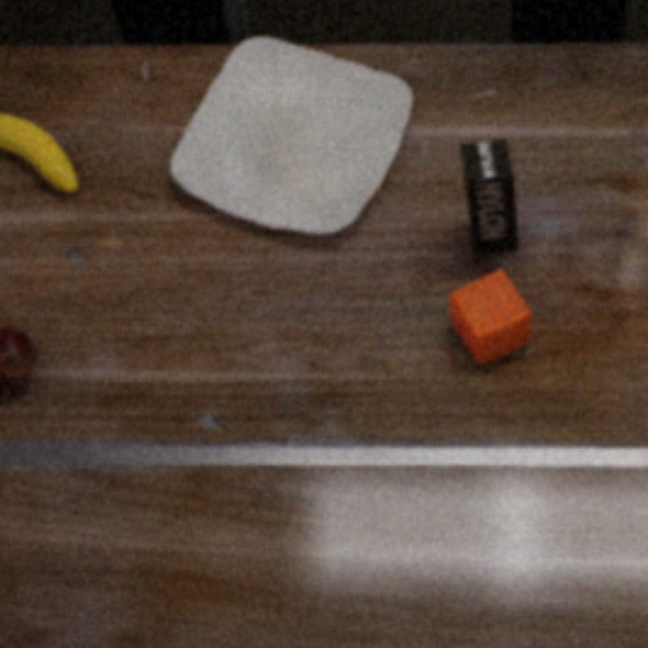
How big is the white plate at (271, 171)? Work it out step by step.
True span: about 20.9 cm
Opposite edges: (199, 108), (387, 170)
Apparent span = sqrt((387 - 199)^2 + (170 - 108)^2) = 198 px
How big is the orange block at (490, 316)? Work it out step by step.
True span: about 7.6 cm
Opposite edges: (473, 282), (508, 352)
Apparent span = sqrt((508 - 473)^2 + (352 - 282)^2) = 78 px
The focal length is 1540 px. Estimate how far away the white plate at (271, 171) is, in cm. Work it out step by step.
Depth = focal length * true span / apparent span = 1540 * 20.9 / 198 = 162.6 cm
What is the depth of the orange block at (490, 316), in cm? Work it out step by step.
Depth = focal length * true span / apparent span = 1540 * 7.6 / 78 = 150.1 cm
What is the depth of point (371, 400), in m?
1.416
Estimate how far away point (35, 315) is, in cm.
149.1
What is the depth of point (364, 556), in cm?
134.3
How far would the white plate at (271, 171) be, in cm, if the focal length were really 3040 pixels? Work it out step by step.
Depth = focal length * true span / apparent span = 3040 * 20.9 / 198 = 320.9 cm
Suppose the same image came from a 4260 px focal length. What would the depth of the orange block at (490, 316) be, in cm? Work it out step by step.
Depth = focal length * true span / apparent span = 4260 * 7.6 / 78 = 415.1 cm
